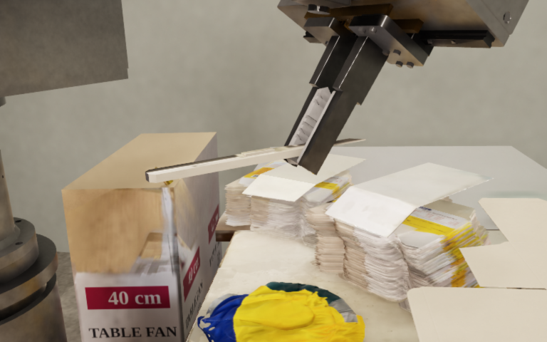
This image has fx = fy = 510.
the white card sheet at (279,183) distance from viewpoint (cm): 86.7
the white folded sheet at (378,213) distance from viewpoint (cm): 65.3
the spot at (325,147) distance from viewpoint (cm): 27.1
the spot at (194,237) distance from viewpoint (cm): 102.9
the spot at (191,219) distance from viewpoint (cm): 100.2
